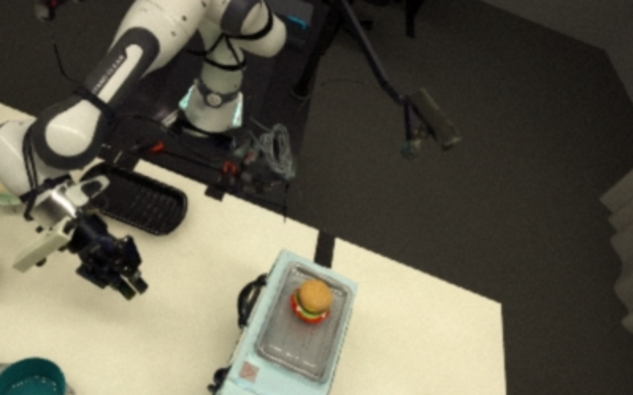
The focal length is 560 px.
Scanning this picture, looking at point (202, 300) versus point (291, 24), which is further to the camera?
point (291, 24)

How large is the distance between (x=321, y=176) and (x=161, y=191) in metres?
1.45

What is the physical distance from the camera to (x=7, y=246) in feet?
3.89

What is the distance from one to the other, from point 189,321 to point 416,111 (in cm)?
69.0

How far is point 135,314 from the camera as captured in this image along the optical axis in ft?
3.91

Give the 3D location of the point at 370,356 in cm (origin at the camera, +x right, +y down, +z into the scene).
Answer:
(12.7, 37.4, 133.3)

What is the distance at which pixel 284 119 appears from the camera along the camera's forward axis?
182.8cm

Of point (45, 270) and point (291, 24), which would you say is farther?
point (291, 24)

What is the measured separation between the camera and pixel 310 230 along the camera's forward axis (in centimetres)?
151.1

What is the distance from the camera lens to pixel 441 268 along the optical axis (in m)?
2.68

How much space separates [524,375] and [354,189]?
113.5 centimetres

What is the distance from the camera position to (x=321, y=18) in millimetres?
2318

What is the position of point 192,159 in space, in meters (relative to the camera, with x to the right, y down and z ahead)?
(-0.347, -0.107, 1.563)

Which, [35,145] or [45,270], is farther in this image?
[45,270]

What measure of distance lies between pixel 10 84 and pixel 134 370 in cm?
186.8

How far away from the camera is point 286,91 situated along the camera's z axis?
1926mm

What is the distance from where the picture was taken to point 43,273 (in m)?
1.18

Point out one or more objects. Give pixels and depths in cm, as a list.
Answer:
- teal pot (18, 394): 102.0 cm
- toy hamburger (314, 306): 105.7 cm
- grey metal baking tray (308, 343): 107.3 cm
